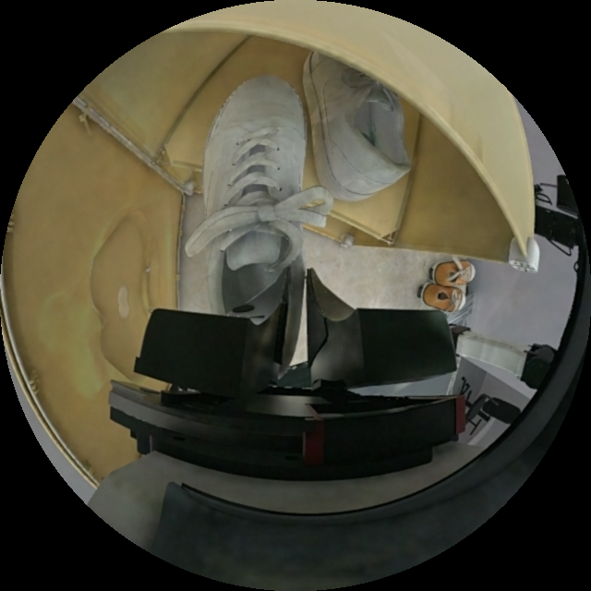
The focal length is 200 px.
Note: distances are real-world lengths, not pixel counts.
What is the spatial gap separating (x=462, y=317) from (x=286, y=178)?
2.690 ft

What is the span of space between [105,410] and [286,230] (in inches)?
8.93

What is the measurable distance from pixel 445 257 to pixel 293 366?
55.1cm

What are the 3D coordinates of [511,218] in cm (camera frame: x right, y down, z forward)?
(12.2, -4.4, 6.3)

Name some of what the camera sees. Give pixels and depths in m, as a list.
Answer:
- orange shoe (464, 275): 0.470 m

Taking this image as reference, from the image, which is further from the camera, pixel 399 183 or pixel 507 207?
pixel 399 183

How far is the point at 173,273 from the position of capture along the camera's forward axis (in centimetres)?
33.3

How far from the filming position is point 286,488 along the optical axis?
1.8 cm

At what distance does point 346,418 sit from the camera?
27mm

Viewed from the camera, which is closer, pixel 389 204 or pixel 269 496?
pixel 269 496

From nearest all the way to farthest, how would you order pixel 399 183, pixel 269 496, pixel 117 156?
pixel 269 496 → pixel 117 156 → pixel 399 183

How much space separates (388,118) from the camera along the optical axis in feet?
0.507

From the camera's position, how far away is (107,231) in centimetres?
12.7

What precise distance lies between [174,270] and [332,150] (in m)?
0.330

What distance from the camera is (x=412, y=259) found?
473 millimetres

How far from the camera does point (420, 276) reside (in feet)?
1.617

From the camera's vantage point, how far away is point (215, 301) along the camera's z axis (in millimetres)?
129

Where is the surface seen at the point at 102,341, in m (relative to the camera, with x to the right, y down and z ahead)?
(-0.195, 0.046, 0.136)
